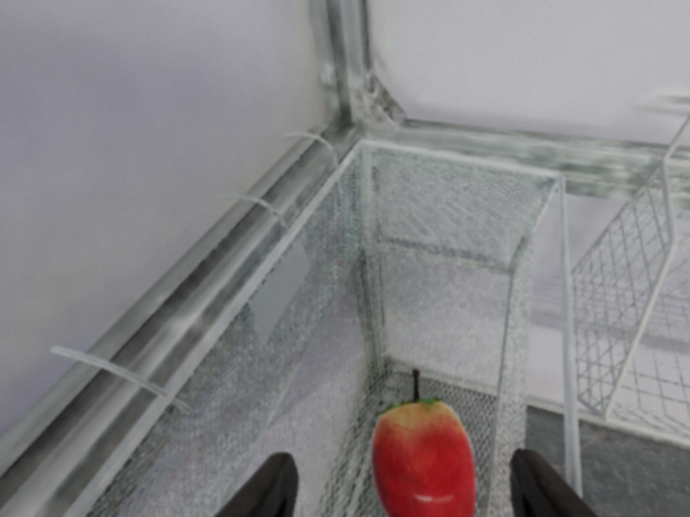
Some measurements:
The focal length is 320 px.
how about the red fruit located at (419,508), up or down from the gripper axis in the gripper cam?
down
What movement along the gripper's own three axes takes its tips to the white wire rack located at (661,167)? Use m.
right by 0.152 m, up by 0.075 m, forward by 0.141 m
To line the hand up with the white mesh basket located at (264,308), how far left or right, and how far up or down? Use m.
left by 0.065 m, up by 0.016 m
